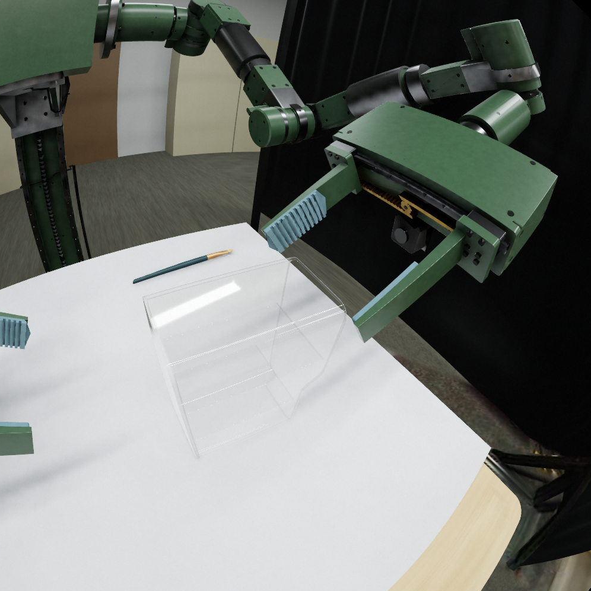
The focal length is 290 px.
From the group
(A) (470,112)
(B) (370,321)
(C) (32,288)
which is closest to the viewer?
(B) (370,321)

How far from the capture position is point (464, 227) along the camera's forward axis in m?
0.132

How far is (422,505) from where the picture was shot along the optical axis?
18.1 centimetres

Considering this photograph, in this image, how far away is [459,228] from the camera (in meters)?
0.136

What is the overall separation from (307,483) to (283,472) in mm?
21

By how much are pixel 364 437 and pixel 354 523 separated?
7.9 centimetres

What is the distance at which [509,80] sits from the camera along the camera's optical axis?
160mm

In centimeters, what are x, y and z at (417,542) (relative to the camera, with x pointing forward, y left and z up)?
(15.4, -10.0, -19.5)

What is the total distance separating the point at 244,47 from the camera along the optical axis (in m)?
0.358

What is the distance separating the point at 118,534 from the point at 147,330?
0.201 m

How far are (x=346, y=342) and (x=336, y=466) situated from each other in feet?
0.473

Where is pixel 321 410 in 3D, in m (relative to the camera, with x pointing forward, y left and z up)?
(0.244, -0.024, -0.104)

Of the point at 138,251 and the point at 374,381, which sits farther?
the point at 138,251

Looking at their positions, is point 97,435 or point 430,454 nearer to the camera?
point 97,435

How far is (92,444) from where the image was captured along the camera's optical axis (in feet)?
0.554

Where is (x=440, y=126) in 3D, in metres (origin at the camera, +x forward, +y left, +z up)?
(0.168, -0.107, 0.125)

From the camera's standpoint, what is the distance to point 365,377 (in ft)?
0.928

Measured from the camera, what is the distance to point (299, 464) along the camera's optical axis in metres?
0.201

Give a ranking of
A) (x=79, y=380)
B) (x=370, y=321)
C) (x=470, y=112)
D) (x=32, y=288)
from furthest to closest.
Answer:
(x=32, y=288) > (x=79, y=380) > (x=470, y=112) > (x=370, y=321)

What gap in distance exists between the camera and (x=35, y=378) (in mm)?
190

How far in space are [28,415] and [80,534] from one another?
0.393 feet

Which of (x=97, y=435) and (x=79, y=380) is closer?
(x=97, y=435)

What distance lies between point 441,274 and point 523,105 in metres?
0.198
